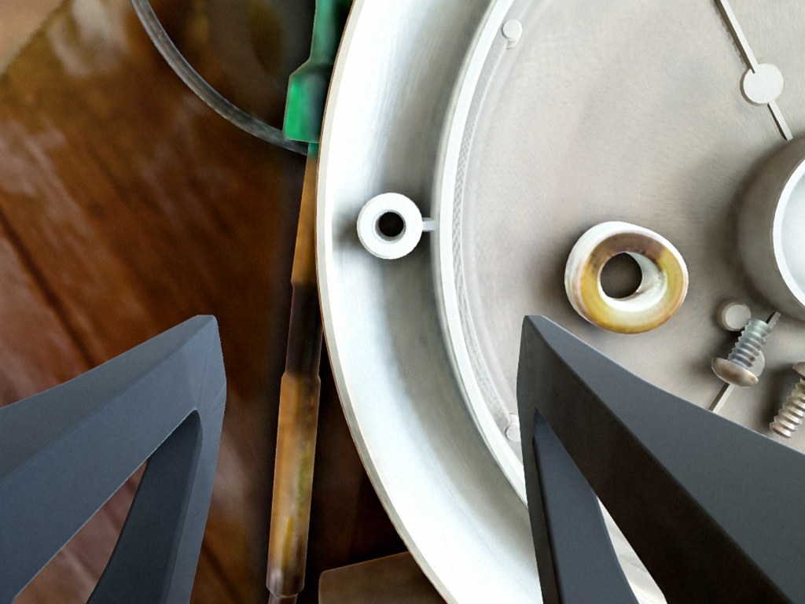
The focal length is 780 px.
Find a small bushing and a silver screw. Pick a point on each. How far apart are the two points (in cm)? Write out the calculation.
Small bushing: pixel (666, 288), depth: about 14.4 cm
Silver screw: pixel (740, 376), depth: about 14.7 cm
Gap across the image: about 2.2 cm
Depth gap = 14.7 - 14.4 = 0.3 cm
Distance = sqrt(gap across the image^2 + depth gap^2) = sqrt(2.2^2 + 0.3^2) = 2.2 cm
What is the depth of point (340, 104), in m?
0.118
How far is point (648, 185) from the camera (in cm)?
15.1
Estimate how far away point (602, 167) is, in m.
0.151
